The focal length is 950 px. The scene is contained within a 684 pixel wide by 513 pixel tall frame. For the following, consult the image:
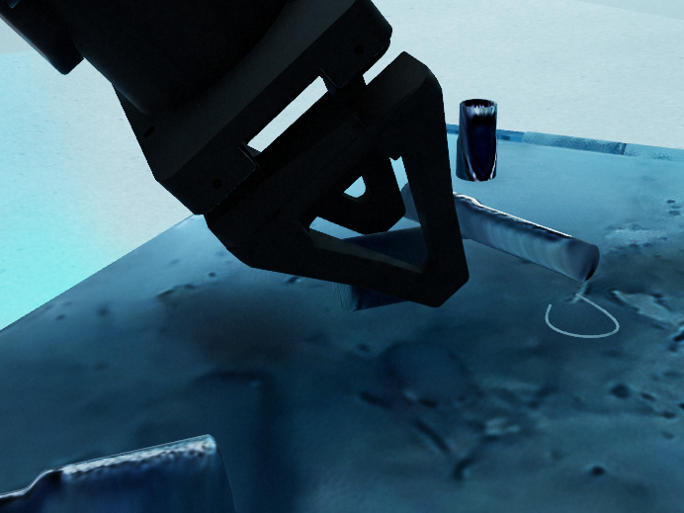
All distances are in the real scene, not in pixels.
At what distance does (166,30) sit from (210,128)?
27 millimetres

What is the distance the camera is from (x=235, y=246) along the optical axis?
0.779 ft

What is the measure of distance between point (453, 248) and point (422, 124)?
0.169ft

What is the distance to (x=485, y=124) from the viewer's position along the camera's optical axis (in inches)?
16.00

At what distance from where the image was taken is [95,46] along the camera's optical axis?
0.764 feet

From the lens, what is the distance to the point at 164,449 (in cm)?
17.6

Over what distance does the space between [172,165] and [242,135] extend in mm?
18

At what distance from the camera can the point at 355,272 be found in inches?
10.47

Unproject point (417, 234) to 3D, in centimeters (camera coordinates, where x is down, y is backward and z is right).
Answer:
(-0.7, -30.9, 2.5)

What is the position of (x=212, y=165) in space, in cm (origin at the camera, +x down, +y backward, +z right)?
(-2.1, -22.0, -3.0)

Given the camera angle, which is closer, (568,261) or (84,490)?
(84,490)

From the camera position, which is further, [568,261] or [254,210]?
[568,261]

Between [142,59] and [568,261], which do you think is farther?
[568,261]

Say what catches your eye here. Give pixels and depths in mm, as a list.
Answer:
- small shiny socket (472, 156): 412 mm

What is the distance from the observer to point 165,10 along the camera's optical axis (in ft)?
0.73

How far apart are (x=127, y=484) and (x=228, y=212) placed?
8.3 cm

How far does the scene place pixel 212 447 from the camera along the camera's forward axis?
175 mm

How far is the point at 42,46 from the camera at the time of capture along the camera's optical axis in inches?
9.11
